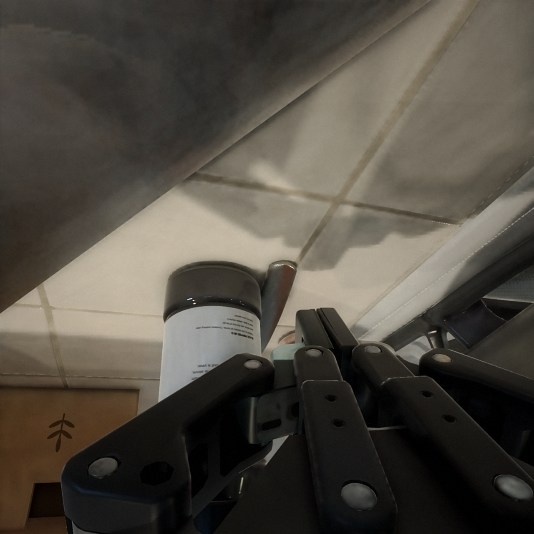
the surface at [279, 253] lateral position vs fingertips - left by 1.1 cm
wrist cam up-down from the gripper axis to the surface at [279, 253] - up by 2.7 cm
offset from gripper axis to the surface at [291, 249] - left by 0.7 cm / up by 2.9 cm
